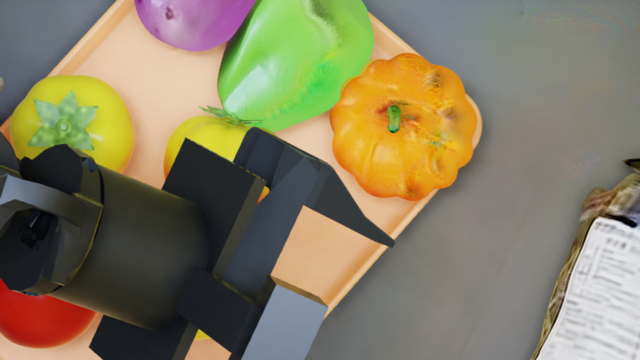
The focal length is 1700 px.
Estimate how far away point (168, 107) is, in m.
1.026
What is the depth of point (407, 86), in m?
0.957
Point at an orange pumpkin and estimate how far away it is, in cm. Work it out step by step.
Pixel: (407, 122)
Edge pixels: (369, 60), (432, 190)
Span in pixels = √((432 − 369)² + (190 − 60)²) = 144 px
Real span ≈ 8.2 cm
Distance = focal length × real span / span in pixels = 1700 × 8.2 / 144 = 96.8 cm
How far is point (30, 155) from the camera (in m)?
0.967
